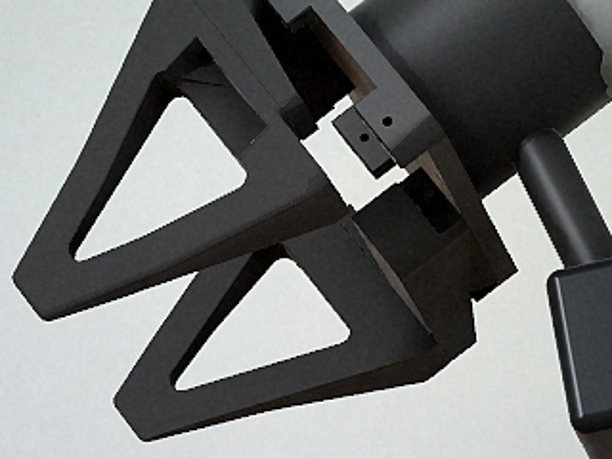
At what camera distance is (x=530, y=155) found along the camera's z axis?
3.741 ft

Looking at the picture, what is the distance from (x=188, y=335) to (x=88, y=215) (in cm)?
9.6

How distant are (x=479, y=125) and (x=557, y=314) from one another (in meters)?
0.055

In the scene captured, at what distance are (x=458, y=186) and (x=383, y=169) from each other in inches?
3.18

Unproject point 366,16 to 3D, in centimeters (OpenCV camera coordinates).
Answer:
(1.5, -5.2, 114.5)

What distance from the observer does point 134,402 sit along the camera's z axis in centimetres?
119.7

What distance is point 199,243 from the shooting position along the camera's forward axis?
3.596 ft

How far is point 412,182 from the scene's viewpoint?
45.33 inches

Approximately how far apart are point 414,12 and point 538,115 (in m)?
0.039

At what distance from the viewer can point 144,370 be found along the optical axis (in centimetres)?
119.9

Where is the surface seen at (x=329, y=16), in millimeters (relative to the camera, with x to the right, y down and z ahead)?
(6, -51, 1116)

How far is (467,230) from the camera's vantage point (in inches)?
45.14

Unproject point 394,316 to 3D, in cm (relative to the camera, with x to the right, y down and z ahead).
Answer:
(2.3, 2.2, 119.2)

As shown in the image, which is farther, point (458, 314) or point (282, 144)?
point (458, 314)

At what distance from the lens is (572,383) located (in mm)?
1102

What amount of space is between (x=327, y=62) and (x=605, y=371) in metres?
0.112

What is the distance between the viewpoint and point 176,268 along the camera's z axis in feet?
3.613

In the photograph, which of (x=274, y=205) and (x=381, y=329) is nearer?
(x=274, y=205)

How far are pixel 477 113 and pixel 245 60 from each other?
0.066 m

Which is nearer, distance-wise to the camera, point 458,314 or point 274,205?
point 274,205

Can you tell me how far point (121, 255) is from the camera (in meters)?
1.105
